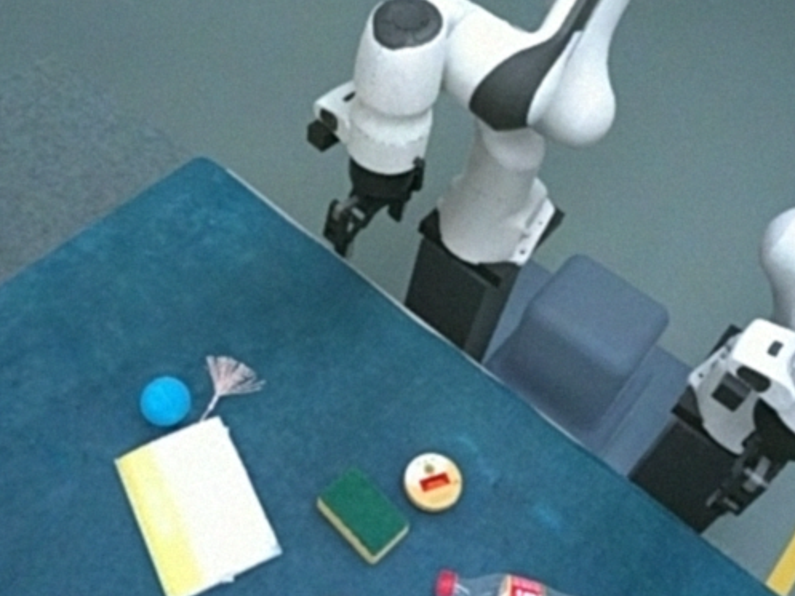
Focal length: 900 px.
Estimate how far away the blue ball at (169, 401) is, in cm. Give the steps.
Actual size ≈ 6.4 cm
Endpoints: (140, 401), (190, 401)
Size in the image = 190 − 140 = 50 px
Depth = focal length × actual size ÷ size in the image = 900 × 6.4 ÷ 50 = 115.2 cm
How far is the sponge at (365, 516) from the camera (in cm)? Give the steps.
Actual size ≈ 11.1 cm
Endpoints: (334, 482), (393, 546)
Size in the image = √((393 − 334)² + (546 − 482)²) = 87 px
Depth = focal length × actual size ÷ size in the image = 900 × 11.1 ÷ 87 = 114.8 cm
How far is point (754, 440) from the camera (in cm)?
87.9
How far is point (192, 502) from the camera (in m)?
1.157
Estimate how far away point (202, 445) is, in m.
1.211
